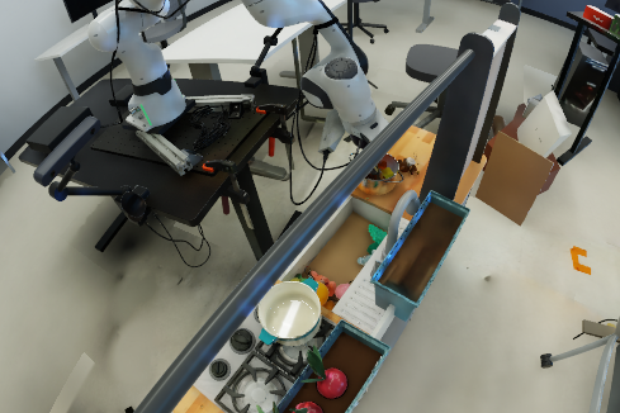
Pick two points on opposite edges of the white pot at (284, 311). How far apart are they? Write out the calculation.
Physical size ≈ 13.2 cm
Edge pixels: (287, 281), (290, 345)
Size in pixels = sqrt((290 - 287)^2 + (345 - 281)^2) = 64 px
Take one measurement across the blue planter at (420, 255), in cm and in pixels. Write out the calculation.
Physical size ≈ 10.2 cm
Edge pixels: (396, 242), (440, 267)
Size in pixels = sqrt((440 - 396)^2 + (267 - 242)^2) = 51 px
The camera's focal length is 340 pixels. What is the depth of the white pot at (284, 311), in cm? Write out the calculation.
Distance = focal length * physical size / size in pixels = 340 * 13.2 / 64 = 70.1 cm
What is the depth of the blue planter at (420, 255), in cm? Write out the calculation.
Distance = focal length * physical size / size in pixels = 340 * 10.2 / 51 = 68.0 cm
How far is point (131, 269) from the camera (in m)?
1.51
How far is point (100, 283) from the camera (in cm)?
146.9
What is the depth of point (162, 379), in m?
0.19
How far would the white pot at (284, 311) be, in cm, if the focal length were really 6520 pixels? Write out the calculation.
Distance = focal length * physical size / size in pixels = 6520 * 13.2 / 64 = 1344.8 cm
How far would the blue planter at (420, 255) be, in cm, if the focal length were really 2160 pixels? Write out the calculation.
Distance = focal length * physical size / size in pixels = 2160 * 10.2 / 51 = 432.0 cm
